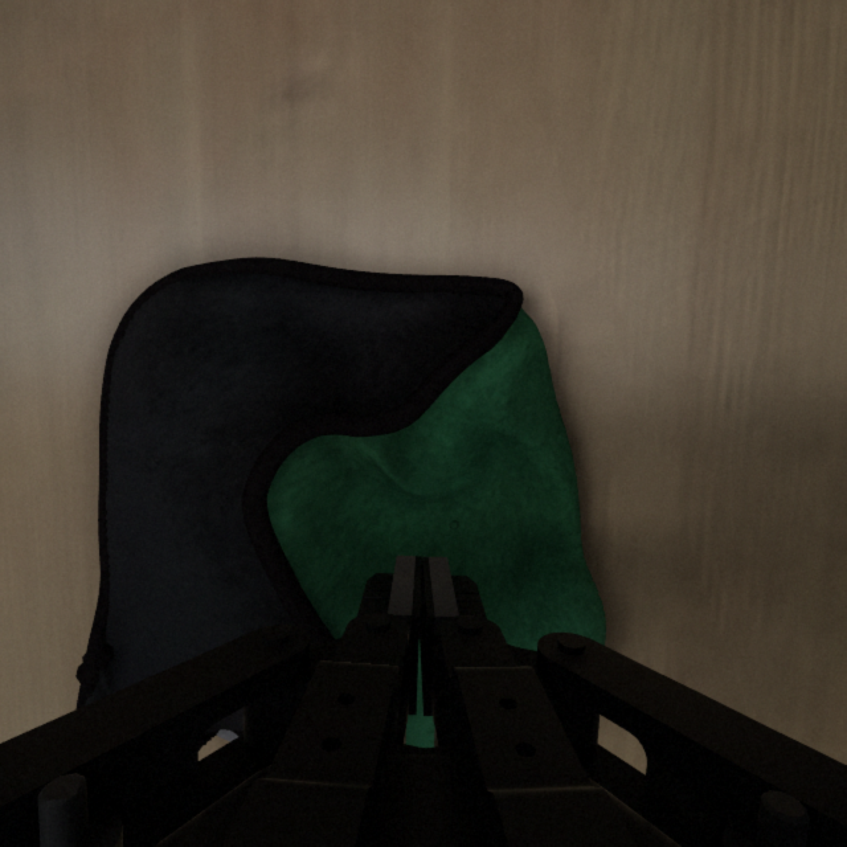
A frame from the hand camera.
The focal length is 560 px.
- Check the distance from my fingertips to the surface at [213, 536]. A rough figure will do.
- 8 cm away.
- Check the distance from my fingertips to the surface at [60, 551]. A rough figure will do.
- 16 cm away.
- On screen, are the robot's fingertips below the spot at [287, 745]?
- No.
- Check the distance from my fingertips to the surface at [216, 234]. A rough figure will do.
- 15 cm away.
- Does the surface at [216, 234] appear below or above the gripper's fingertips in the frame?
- In the frame, the surface at [216, 234] is above the gripper's fingertips.
